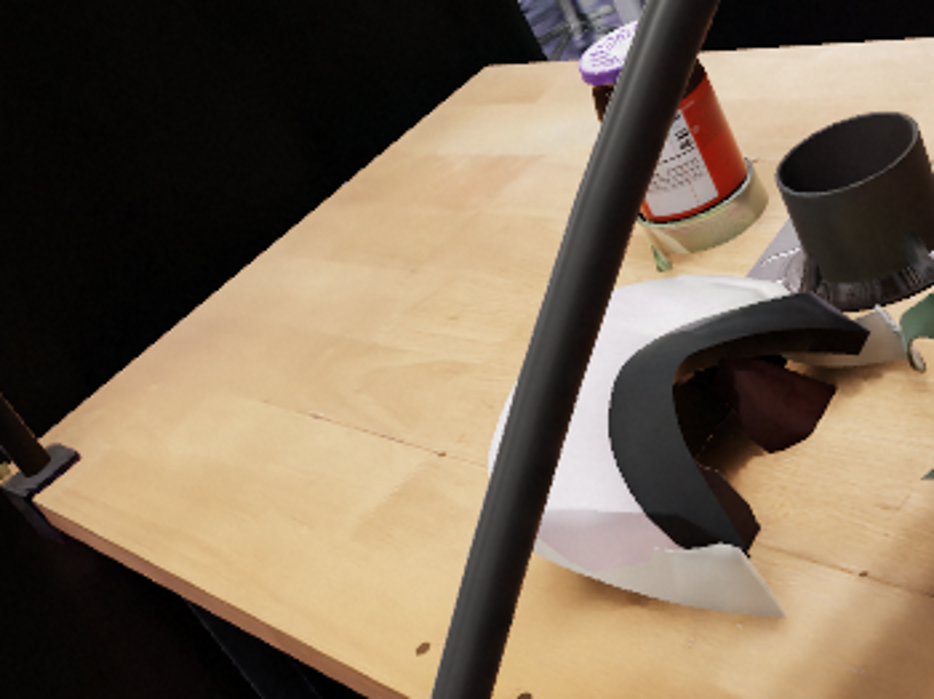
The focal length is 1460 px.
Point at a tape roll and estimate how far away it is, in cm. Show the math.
Pixel: (700, 230)
Opposite edges: (650, 245), (765, 184)
Span in pixels = sqrt((765 - 650)**2 + (245 - 184)**2) = 130 px
Actual span ~ 8.1 cm
Depth = focal length * actual span / span in pixels = 1460 * 8.1 / 130 = 91.0 cm
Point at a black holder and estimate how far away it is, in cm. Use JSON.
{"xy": [849, 230], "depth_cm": 76.5}
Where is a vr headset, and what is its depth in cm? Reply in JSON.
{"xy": [639, 534], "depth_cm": 64.5}
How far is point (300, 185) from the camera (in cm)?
133.8
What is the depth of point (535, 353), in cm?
10.0
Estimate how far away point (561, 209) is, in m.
1.054
